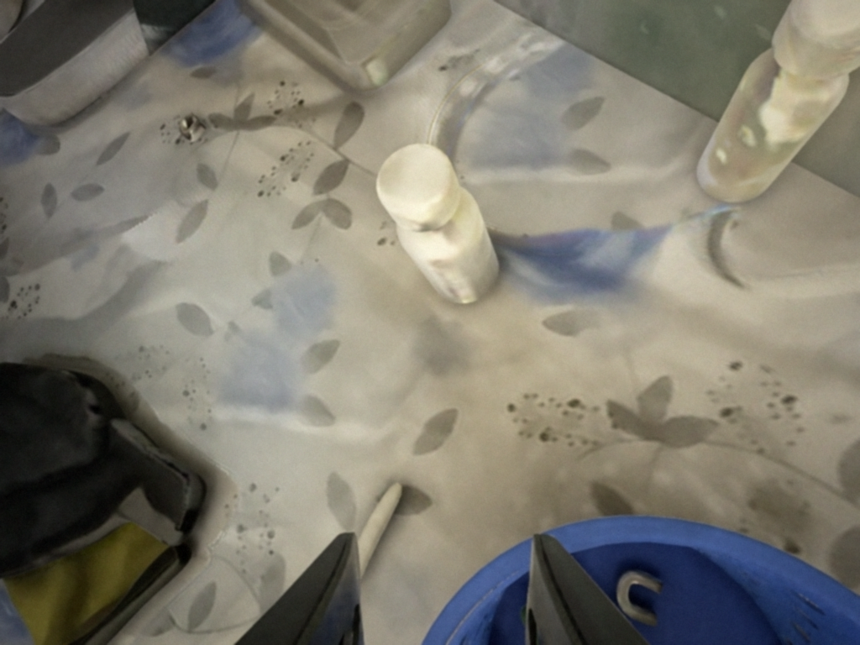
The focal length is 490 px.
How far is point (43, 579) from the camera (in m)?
0.296
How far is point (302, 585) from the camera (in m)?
0.074
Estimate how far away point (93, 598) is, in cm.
28.1
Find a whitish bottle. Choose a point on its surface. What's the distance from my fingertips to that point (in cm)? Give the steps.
Where the fingertips would meet: pixel (440, 564), depth ≈ 9.4 cm
Whitish bottle: pixel (755, 118), depth ≈ 19.9 cm
Ahead = object depth - fingertip depth = 19.9 - 9.4 = 10.5 cm
Right of the fingertips ≈ 12.9 cm
Down from the fingertips ≈ -12.8 cm
Total distance = sqrt(ahead^2 + right^2 + down^2) = sqrt(10.5^2 + 12.9^2 + (-12.8)^2) = 21.0 cm
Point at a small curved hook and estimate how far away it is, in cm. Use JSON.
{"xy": [623, 589], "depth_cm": 21.4}
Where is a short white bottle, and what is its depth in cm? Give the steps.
Position in the image: (447, 267)
Opposite edges: (421, 270), (487, 232)
Size in the image = sqrt((487 - 421)^2 + (270 - 232)^2) = 76 px
Physical size ≈ 3.7 cm
Distance = focal length * physical size / size in the image = 490 * 3.7 / 76 = 23.9 cm
